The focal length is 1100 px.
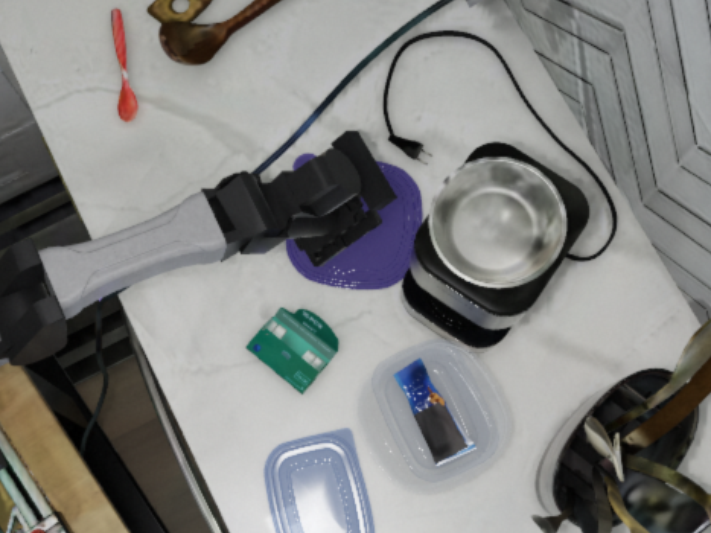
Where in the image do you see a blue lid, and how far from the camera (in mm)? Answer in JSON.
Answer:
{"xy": [320, 512], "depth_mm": 1337}

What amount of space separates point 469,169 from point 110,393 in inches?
52.87

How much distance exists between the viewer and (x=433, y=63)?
148.1 cm

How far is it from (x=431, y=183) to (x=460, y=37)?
0.208 meters

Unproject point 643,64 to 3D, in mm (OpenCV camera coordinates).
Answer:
(307, -216, 1217)

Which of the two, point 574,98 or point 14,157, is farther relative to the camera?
point 14,157

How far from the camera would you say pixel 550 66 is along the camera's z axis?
1.461 metres

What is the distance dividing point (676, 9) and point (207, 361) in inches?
26.69

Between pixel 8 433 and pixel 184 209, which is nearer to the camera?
pixel 184 209

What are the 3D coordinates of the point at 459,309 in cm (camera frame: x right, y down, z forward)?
(11.2, 4.7, 121.4)

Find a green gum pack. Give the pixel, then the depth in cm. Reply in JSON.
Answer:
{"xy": [285, 347], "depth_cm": 137.2}

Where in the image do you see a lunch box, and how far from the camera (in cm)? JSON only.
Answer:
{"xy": [442, 358], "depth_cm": 135.6}

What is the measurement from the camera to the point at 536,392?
138.0cm

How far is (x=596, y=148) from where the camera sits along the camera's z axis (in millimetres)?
1449

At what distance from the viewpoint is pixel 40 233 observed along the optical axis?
2352 millimetres

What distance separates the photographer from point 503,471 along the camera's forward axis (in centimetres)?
135.6

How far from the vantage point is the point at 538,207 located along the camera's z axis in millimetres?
1167

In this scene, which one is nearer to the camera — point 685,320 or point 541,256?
point 541,256

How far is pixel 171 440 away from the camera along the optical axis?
4.791 ft

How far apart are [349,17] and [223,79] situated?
19.0 cm
